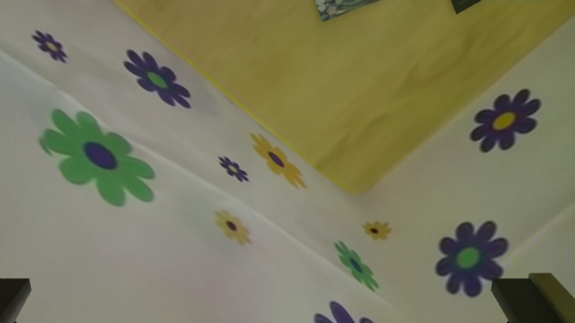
1. Please tell me the depth of the spot at pixel (x=558, y=295) as seen from the camera.
10.6 cm
2. Give me the range from the camera to the spot at pixel (x=322, y=16).
50.0 cm
3. Distance from camera to the spot at pixel (x=331, y=9) minus distance to the spot at pixel (x=536, y=289): what is it?
38.8 cm
4. If you stretched a string from the spot at pixel (x=331, y=9) straight to the spot at pixel (x=524, y=321), how long would it be?
42.9 cm
5. Q: distance between the spot at pixel (x=322, y=16) and the spot at pixel (x=530, y=307)?
42.4 cm
6. Depth estimate for the spot at pixel (x=12, y=305), please.
10.6 cm
7. What's the 3D distance the spot at pixel (x=558, y=295) to the spot at pixel (x=12, y=305)?
10.1 cm
